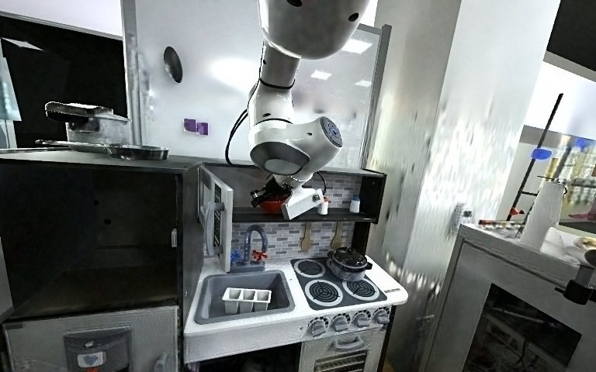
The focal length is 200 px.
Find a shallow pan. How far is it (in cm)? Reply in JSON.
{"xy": [154, 153], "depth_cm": 44.9}
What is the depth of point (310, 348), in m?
0.595
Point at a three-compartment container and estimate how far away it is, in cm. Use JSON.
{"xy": [261, 303], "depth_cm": 59.4}
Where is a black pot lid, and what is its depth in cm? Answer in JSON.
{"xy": [351, 260], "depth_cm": 69.3}
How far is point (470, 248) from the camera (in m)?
0.748
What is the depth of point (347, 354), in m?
0.639
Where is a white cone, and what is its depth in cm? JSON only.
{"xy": [549, 196], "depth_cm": 61.2}
